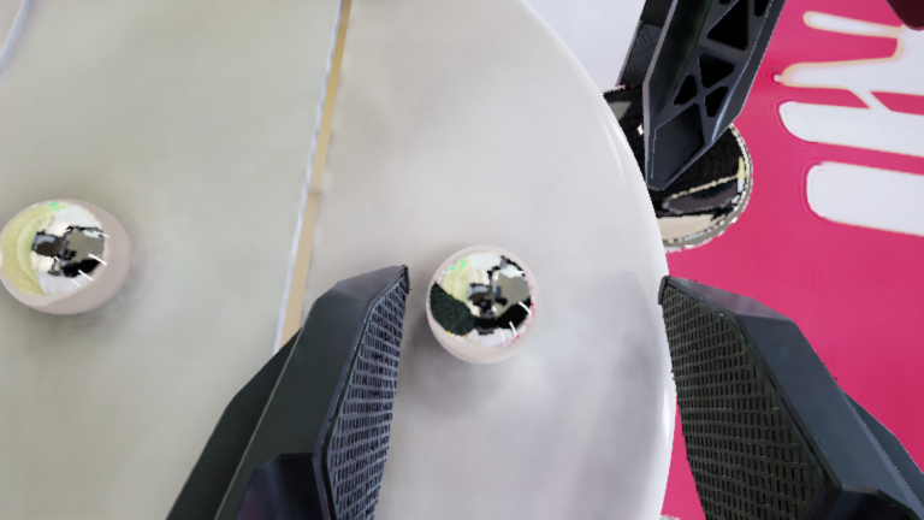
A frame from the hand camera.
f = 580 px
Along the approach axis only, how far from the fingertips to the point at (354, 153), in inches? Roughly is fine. 1 in
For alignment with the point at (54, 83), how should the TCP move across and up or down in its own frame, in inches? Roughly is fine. Left 4 in and up 1 in
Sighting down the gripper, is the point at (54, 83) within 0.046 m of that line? No
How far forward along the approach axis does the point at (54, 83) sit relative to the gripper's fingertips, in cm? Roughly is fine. 4 cm
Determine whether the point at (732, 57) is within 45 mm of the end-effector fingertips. No
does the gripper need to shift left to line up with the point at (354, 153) Yes
